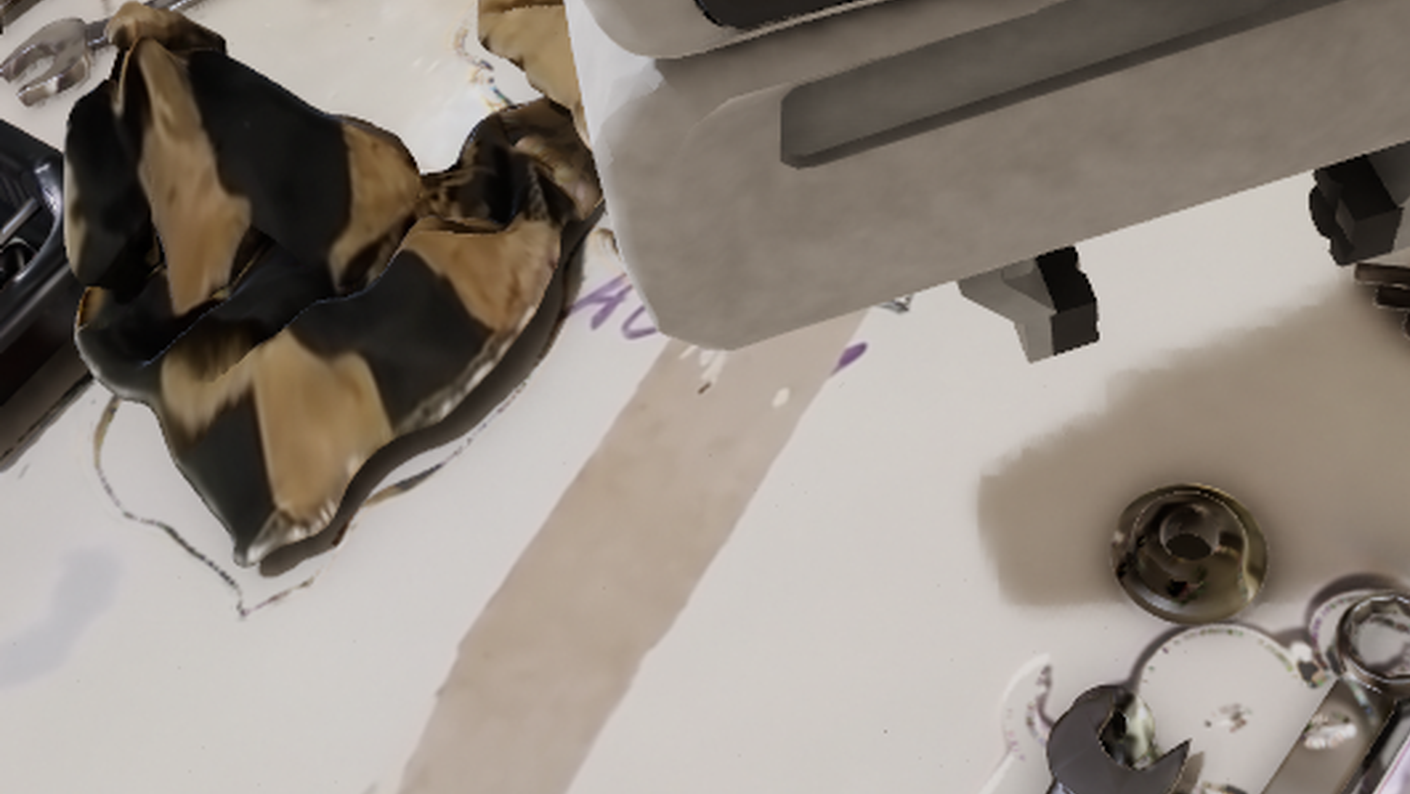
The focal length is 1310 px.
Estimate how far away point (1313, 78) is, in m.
0.19
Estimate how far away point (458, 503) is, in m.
0.39
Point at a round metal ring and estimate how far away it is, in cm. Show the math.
Location: (1214, 593)
Endpoints: (1109, 555), (1268, 555)
Span in pixels = 1268 - 1109 = 159 px
True span: about 3.9 cm
Depth = focal length * true span / span in pixels = 1310 * 3.9 / 159 = 32.1 cm
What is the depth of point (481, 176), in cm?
42.3
